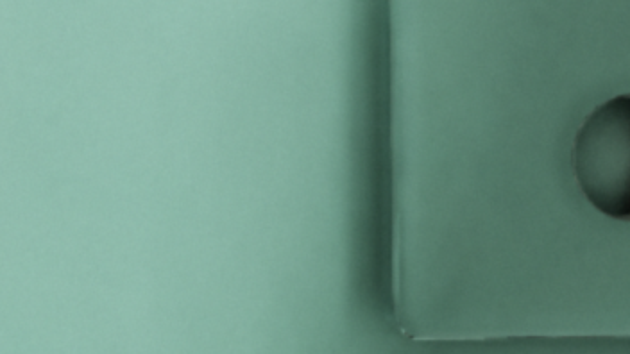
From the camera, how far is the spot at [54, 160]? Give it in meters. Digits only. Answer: 0.205
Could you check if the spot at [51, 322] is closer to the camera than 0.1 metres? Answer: No
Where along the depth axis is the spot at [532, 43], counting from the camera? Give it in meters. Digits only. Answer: 0.191
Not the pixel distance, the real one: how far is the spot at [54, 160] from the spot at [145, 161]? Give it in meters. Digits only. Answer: 0.013
